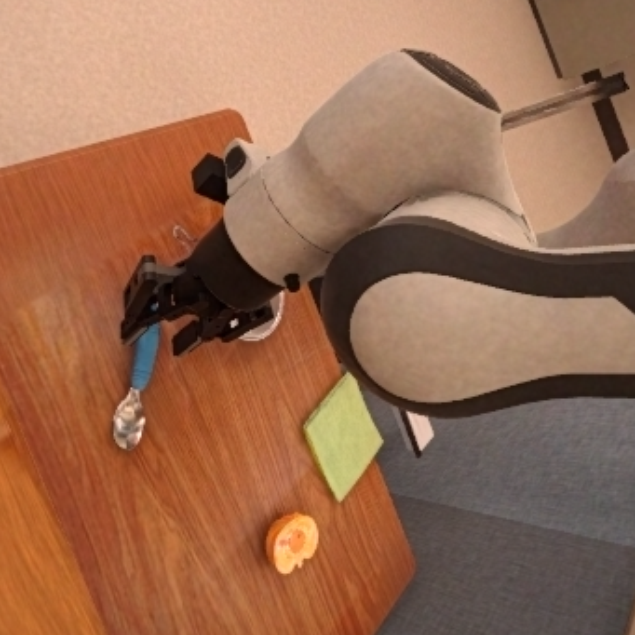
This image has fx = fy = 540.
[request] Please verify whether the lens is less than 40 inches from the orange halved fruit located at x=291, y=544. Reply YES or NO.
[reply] YES.
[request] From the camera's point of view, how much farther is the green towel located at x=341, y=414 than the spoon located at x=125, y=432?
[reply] 8.2 inches.
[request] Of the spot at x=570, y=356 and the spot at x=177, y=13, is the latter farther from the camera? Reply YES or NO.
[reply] YES.
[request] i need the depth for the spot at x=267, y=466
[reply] 24.6 inches.
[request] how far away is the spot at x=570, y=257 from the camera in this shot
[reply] 9.8 inches.
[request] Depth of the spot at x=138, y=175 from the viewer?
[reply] 20.4 inches.
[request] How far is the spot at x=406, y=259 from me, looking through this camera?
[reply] 10.0 inches.
